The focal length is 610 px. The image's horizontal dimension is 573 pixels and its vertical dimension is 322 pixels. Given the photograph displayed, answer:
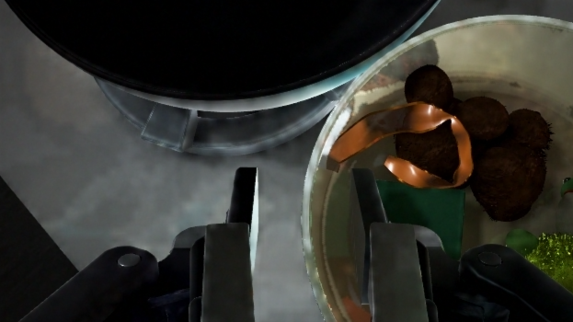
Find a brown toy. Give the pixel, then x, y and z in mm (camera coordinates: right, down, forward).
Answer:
(470, 138), at (61, -7, 203)

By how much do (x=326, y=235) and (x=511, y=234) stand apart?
66 mm

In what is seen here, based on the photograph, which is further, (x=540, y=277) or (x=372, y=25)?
(x=372, y=25)

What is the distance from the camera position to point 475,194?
0.214 metres

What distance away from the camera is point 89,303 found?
12.0cm

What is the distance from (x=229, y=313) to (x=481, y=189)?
127 millimetres

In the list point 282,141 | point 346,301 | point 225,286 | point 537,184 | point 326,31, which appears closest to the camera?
point 225,286

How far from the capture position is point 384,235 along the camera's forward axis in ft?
0.426

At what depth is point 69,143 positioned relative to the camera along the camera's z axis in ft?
0.907

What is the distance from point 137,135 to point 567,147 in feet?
0.588

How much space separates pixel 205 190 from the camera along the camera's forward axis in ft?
0.878

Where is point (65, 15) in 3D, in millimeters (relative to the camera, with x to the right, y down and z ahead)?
(-81, -54, 225)

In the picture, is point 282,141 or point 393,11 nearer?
point 393,11

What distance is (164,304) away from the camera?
13.3cm

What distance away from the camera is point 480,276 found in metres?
0.128

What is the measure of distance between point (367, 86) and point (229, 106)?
0.043 metres

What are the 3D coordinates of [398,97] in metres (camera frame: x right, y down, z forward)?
(0.042, -0.023, 0.227)

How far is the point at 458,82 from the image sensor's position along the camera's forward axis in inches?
9.02
